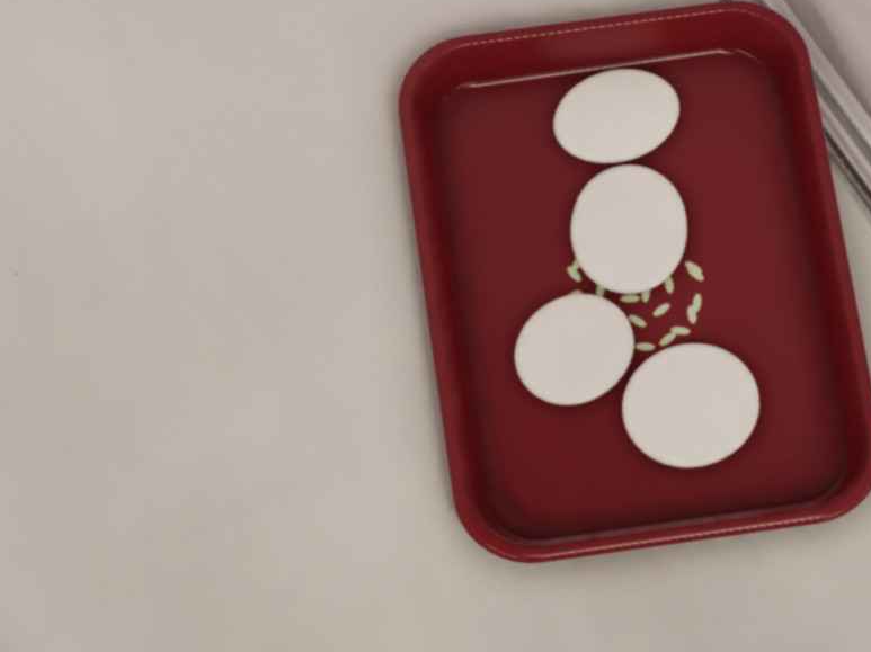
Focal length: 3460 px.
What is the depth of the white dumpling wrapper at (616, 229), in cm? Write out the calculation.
Physical size ~ 5.0 cm
Edge pixels: (570, 229), (687, 229)
Size in pixels = 687 - 570 = 117 px
Distance from the camera = focal length * physical size / size in pixels = 3460 * 5.0 / 117 = 147.9 cm
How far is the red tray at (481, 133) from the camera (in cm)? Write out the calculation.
Physical size ~ 23.7 cm
Edge pixels: (603, 17), (677, 542)
Size in pixels = sqrt((677 - 603)**2 + (542 - 17)**2) = 530 px
Distance from the camera = focal length * physical size / size in pixels = 3460 * 23.7 / 530 = 154.7 cm
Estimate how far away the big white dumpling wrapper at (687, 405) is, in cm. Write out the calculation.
Physical size ~ 5.8 cm
Edge pixels: (621, 405), (759, 405)
Size in pixels = 759 - 621 = 138 px
Distance from the camera = focal length * physical size / size in pixels = 3460 * 5.8 / 138 = 145.4 cm
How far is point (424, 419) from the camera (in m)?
1.458
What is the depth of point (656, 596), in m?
1.431
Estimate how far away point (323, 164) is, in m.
1.500
